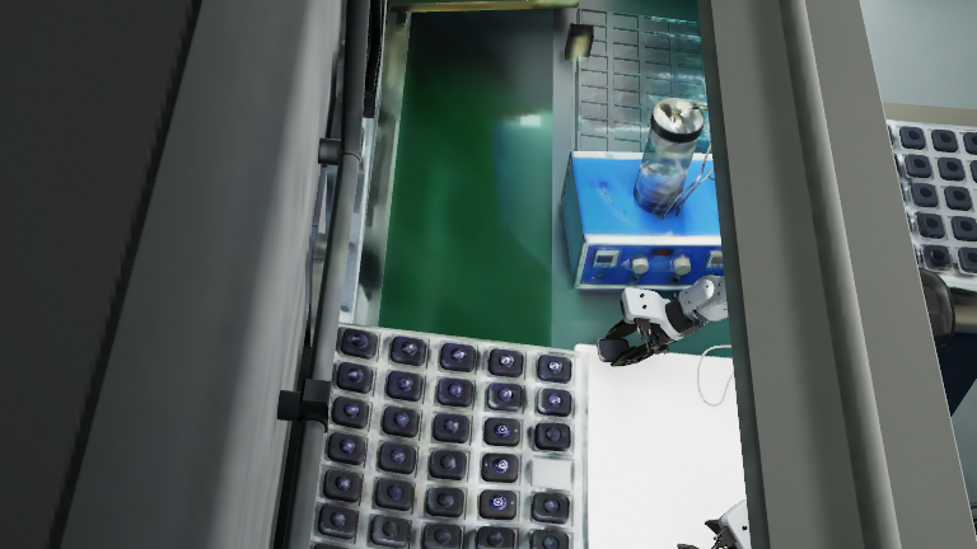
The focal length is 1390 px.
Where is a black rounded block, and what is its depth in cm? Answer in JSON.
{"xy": [555, 440], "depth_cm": 187.8}
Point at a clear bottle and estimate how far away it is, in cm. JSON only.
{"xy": [660, 156], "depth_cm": 208.8}
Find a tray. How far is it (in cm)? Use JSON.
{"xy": [571, 484], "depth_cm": 185.0}
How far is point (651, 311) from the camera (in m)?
1.990
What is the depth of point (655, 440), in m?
2.040
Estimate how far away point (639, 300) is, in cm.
199.5
